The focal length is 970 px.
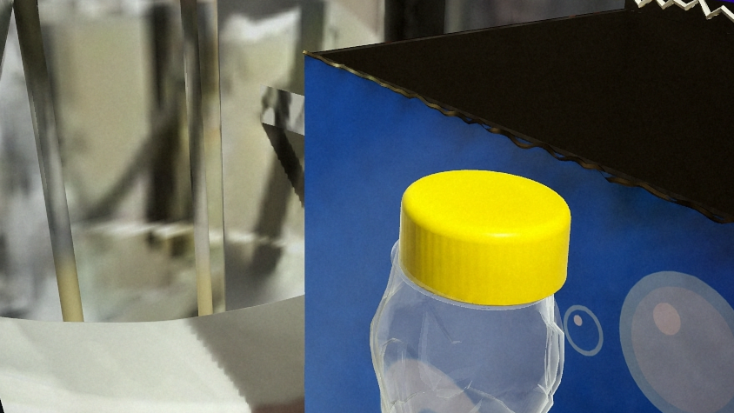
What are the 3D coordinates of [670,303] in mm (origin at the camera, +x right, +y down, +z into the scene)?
(65, 21, 210)

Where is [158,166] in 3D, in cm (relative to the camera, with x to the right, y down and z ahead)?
(-16.5, -3.2, 77.1)

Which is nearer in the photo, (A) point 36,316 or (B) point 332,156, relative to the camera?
(B) point 332,156

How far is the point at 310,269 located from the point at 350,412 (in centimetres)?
5.0

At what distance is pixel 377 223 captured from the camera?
0.954 feet

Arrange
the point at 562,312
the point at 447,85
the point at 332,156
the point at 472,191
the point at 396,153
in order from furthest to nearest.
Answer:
1. the point at 447,85
2. the point at 332,156
3. the point at 396,153
4. the point at 562,312
5. the point at 472,191

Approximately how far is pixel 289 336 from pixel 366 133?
219 millimetres

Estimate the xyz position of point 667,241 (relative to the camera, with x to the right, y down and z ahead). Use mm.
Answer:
(64, 7, 207)

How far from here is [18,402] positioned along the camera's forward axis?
1.187ft

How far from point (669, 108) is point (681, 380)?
0.192 metres

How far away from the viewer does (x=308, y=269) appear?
0.329 metres

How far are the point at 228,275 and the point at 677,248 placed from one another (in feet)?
2.295

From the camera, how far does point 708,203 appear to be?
14.79 inches

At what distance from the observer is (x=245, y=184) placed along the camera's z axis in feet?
2.808

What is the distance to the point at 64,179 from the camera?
724 millimetres

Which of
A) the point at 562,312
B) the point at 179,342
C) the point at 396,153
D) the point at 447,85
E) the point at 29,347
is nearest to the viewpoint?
the point at 562,312

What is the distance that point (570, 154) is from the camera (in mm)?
227

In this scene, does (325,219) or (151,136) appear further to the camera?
(151,136)

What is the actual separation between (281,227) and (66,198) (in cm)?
22.7

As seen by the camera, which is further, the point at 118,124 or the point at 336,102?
the point at 118,124

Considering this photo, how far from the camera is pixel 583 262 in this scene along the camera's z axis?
0.747ft

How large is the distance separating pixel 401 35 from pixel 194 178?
0.838 ft

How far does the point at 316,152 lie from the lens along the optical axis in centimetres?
30.9
